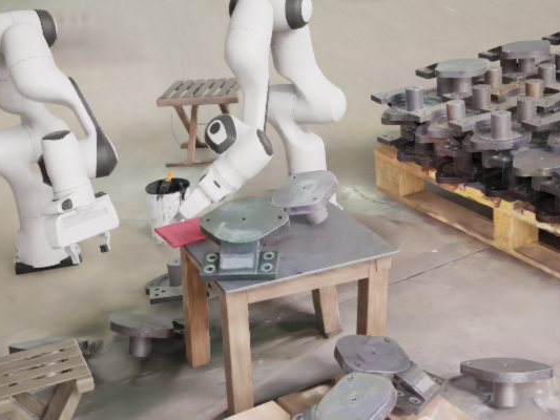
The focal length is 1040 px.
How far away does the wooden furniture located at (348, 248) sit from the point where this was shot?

2.0 metres

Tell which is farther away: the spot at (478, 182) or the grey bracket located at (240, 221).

The spot at (478, 182)

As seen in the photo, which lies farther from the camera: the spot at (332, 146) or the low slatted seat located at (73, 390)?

The spot at (332, 146)

